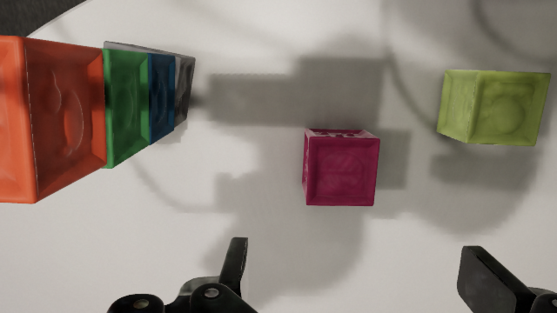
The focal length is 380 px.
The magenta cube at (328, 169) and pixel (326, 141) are 2 cm apart.
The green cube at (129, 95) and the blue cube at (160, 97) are 5 cm apart.
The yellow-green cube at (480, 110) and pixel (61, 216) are 37 cm apart.
